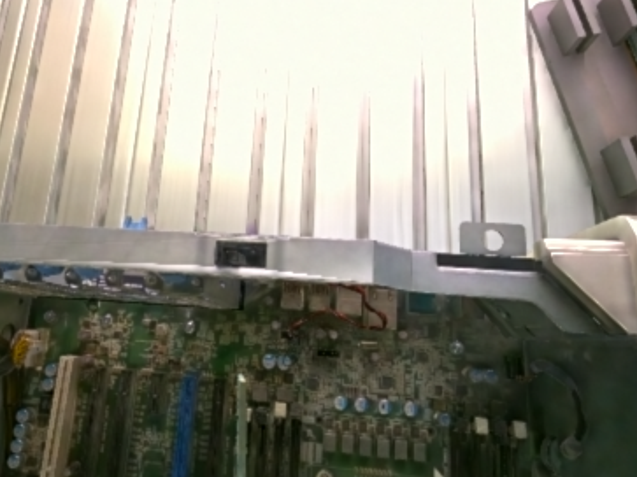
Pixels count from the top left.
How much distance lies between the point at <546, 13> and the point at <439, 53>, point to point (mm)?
82 millimeters

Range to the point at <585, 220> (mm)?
372 millimeters

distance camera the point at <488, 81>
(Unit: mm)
392 millimeters

